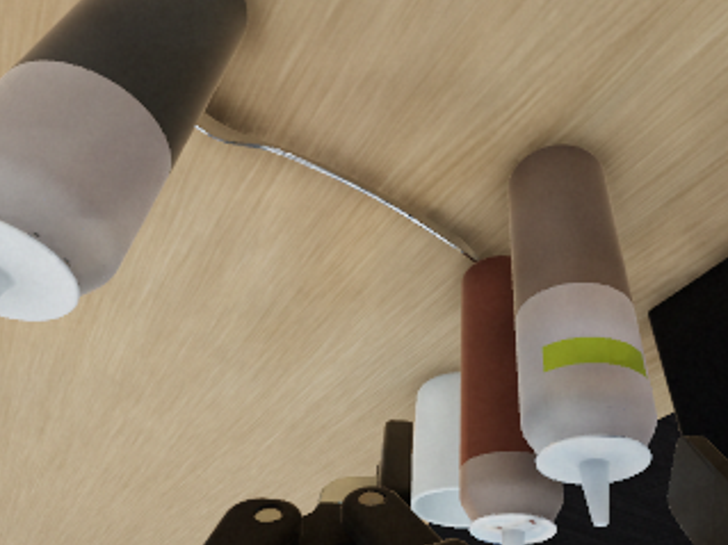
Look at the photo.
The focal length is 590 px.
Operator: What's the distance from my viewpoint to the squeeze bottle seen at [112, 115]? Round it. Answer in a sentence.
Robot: The camera is separated from the squeeze bottle seen at [112, 115] by 7 inches.
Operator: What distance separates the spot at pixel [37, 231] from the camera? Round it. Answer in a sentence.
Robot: The distance between the camera and the spot at pixel [37, 231] comes out to 6 inches.
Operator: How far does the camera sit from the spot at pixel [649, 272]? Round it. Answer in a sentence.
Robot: In camera coordinates, the spot at pixel [649, 272] has a depth of 13 inches.
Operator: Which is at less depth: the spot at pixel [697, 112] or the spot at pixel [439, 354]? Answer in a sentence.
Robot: The spot at pixel [697, 112] and the spot at pixel [439, 354] differ in depth, and the closer of them is the spot at pixel [697, 112].
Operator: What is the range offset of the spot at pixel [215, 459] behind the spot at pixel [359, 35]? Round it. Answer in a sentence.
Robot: The depth of the spot at pixel [215, 459] minus the depth of the spot at pixel [359, 35] comes out to 14 inches.
